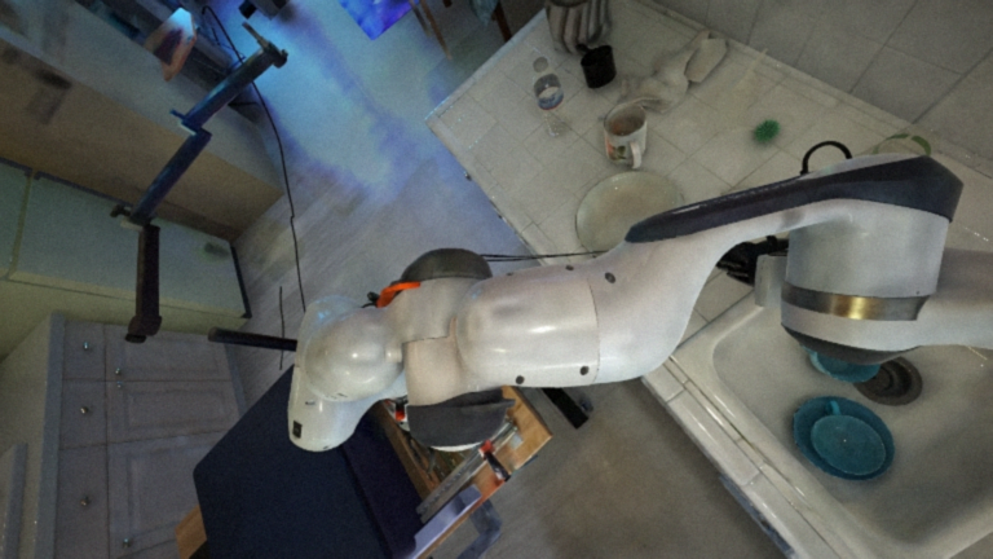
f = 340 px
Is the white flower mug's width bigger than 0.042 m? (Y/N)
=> Y.
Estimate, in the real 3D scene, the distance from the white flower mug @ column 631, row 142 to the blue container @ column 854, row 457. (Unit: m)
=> 0.733
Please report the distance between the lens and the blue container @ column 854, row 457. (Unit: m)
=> 0.632
